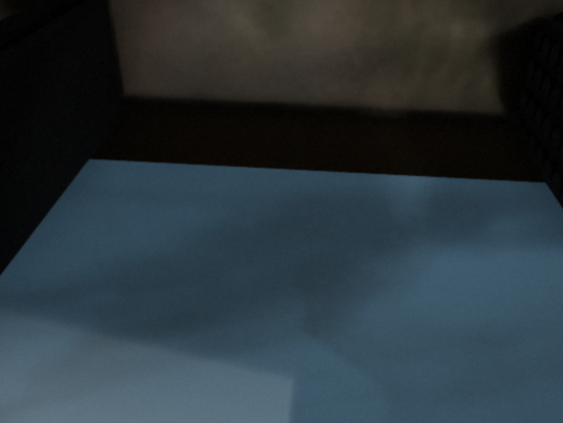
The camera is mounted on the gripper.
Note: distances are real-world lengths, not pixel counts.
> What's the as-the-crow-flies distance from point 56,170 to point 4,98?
about 16 mm
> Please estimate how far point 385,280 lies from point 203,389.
about 59 mm
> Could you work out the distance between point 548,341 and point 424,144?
about 54 mm
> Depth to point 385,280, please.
about 117 mm
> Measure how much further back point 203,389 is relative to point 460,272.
about 35 mm
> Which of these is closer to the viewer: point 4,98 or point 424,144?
point 4,98
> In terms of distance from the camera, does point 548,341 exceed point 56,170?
yes
